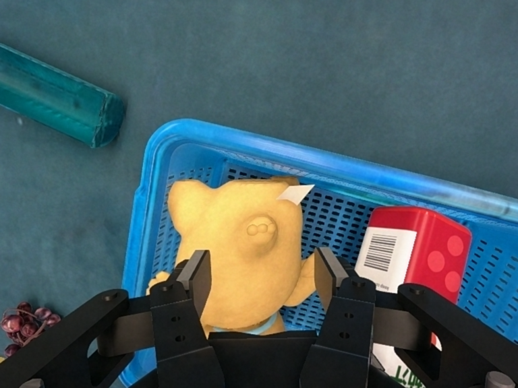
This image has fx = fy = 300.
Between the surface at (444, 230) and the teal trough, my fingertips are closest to the surface at (444, 230).
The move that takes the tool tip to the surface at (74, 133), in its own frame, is 19.8 cm to the left, 7.1 cm up and 17.8 cm forward.
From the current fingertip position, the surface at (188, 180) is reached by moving 6.3 cm to the left, 3.0 cm up and 11.1 cm forward.
